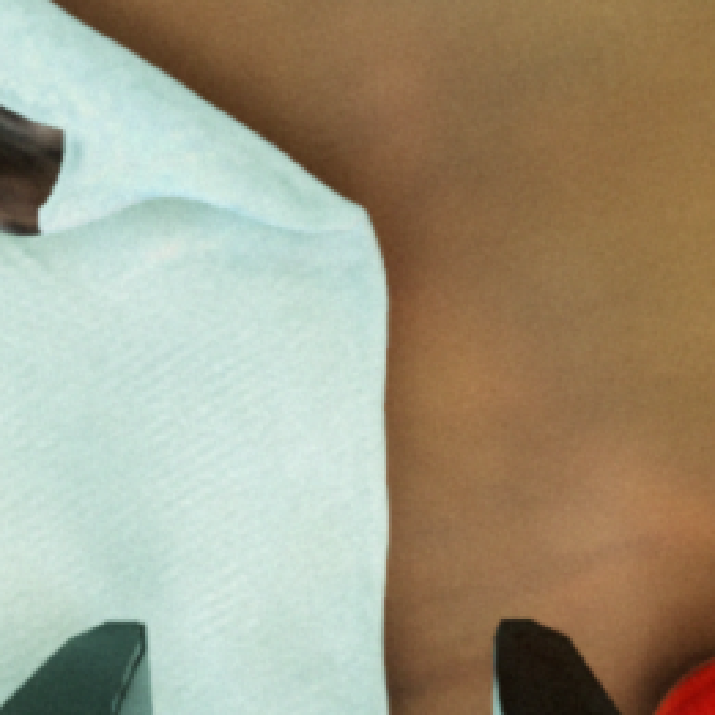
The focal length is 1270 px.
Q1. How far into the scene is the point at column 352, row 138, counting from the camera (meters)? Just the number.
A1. 0.191

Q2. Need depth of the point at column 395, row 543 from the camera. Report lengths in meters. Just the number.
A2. 0.225

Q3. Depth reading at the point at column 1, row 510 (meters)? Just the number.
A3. 0.210

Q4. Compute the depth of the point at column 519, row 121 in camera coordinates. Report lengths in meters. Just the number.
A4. 0.192

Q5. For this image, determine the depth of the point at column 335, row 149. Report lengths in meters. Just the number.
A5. 0.191

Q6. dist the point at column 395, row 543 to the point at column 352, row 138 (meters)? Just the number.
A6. 0.074

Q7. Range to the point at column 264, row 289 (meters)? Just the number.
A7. 0.194

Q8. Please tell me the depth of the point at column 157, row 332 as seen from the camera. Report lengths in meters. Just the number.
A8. 0.196

